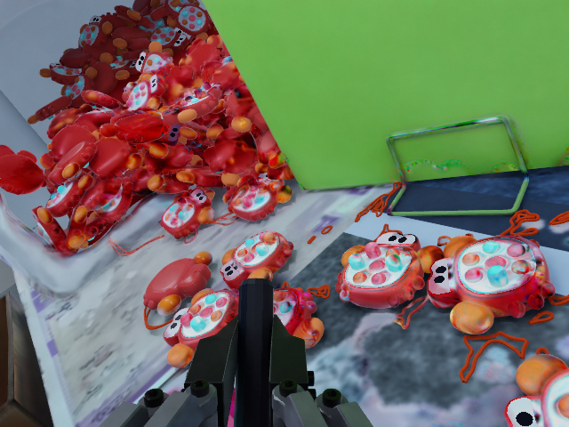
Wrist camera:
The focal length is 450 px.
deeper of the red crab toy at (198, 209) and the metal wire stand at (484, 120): red crab toy
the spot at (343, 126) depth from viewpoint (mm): 605
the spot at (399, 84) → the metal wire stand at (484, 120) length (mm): 102
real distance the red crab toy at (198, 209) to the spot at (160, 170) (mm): 107
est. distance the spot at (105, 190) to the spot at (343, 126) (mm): 449
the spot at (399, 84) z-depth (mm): 521
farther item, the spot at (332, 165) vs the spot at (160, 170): spot at (160, 170)
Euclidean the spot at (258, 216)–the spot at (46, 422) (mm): 391
